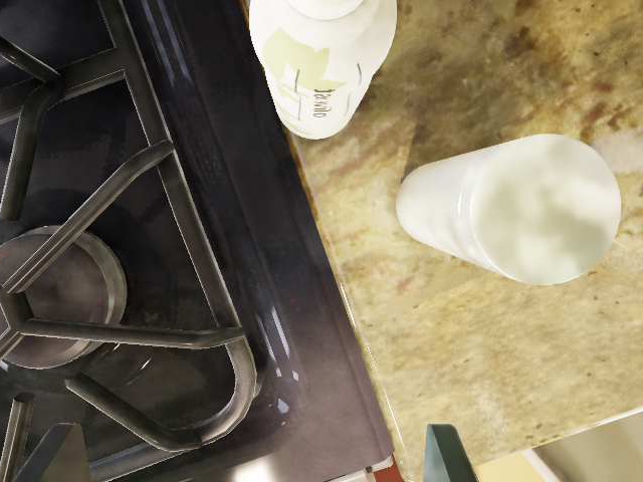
Please give distance of the grate located at [38, 96] from pixel [460, 414].
0.325 m

hey which is further back, the grate located at [38, 96] or the white bottle located at [339, 70]
the grate

Tell me if pixel [460, 414] is beyond 0.75 m from the camera. Answer yes or no.
no

Which of pixel [25, 129] or pixel [375, 335] is the shorter distance from the camera?
pixel [25, 129]

From the camera's point of view, is pixel [520, 56] more than 0.2 m away? Answer yes or no.
yes

What's the camera depth reading for pixel [161, 298]?
0.338 m

Could you work out the distance between pixel [614, 72] and the white bottle located at [339, 70]?
0.248 m

